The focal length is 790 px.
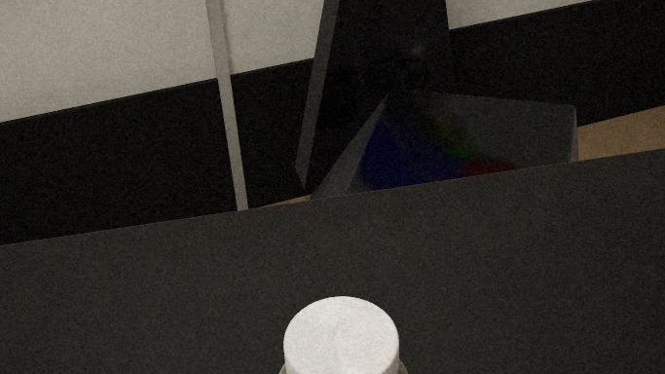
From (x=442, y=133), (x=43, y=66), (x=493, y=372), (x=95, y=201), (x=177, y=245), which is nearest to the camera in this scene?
(x=493, y=372)

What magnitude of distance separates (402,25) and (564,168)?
2.714 ft

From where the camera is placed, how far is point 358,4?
1244 mm

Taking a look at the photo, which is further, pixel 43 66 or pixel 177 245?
pixel 43 66

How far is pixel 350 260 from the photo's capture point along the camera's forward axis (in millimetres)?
451

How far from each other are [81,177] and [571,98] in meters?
1.04

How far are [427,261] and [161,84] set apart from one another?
1.02 meters

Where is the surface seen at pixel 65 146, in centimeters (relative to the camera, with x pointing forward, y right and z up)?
(137.9, -46.5, 7.0)

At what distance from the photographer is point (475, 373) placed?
388mm

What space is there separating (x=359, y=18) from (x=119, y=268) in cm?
88.3

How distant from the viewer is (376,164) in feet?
3.78

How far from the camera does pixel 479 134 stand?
46.76 inches

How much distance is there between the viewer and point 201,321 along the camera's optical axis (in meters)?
0.42

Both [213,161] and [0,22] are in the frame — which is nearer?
[0,22]

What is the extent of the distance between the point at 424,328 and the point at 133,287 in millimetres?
162

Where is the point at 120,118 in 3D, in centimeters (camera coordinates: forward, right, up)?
(138.2, -37.1, 12.0)

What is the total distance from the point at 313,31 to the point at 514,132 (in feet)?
1.43

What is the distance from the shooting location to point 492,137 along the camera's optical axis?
1180mm

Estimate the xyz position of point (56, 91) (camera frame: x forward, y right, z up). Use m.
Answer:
(1.323, -0.460, 0.160)

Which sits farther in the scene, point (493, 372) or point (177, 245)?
point (177, 245)

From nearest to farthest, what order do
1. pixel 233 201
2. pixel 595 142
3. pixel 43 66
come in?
pixel 43 66
pixel 233 201
pixel 595 142

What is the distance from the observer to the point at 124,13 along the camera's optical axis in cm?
128.1

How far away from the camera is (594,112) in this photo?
5.850 ft
